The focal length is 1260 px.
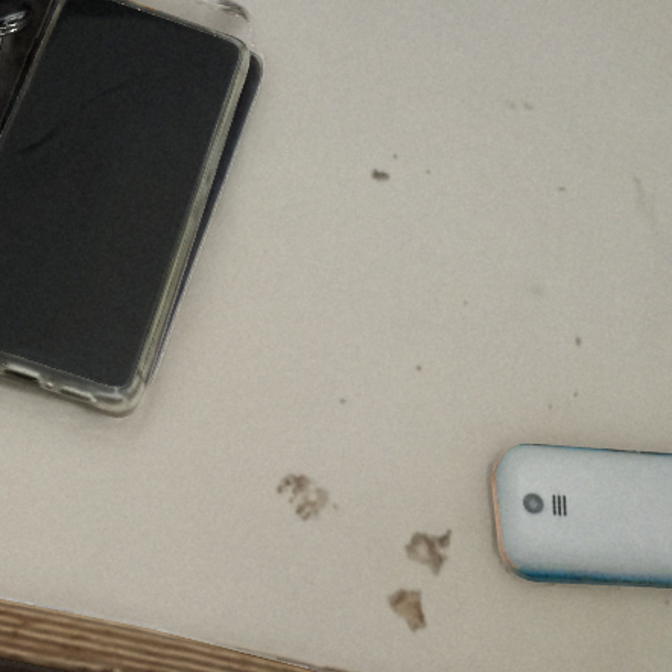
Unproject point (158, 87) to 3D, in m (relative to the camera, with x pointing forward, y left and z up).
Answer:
(0.545, 0.077, 0.108)

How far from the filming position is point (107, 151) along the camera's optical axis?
0.53 meters

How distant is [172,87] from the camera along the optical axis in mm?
546

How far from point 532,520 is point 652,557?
50 mm

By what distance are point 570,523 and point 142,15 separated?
0.947ft

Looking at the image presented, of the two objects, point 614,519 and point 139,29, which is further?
point 139,29

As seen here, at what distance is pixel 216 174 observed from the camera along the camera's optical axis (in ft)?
1.78

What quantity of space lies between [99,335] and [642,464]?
0.739ft

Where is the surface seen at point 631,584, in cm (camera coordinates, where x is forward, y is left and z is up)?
(49.9, -11.7, -9.9)

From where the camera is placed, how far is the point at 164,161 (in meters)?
0.53

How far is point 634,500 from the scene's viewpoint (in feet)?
1.66

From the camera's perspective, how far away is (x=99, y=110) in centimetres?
53.6

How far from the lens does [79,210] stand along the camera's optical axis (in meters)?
0.52

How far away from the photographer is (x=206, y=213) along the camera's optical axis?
535 millimetres

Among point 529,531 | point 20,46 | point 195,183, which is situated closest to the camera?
point 529,531

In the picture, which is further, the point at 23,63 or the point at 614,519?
the point at 23,63

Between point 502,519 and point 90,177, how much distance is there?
219mm
